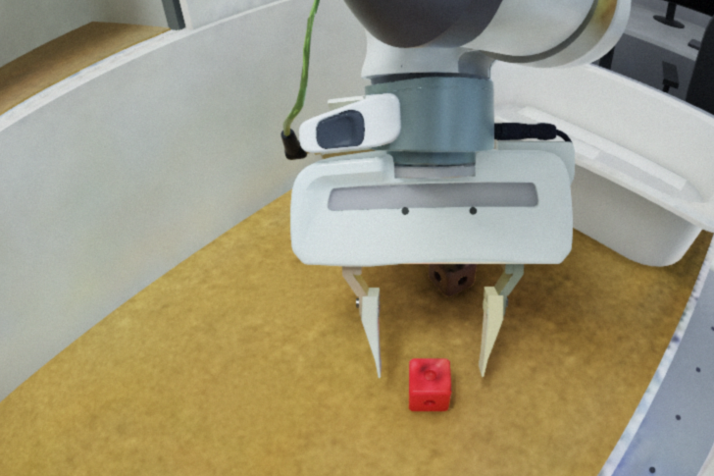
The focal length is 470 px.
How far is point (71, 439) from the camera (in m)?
0.38
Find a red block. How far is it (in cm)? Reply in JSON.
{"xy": [433, 388], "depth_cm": 35.9}
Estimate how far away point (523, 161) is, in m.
0.29
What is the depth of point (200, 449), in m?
0.37
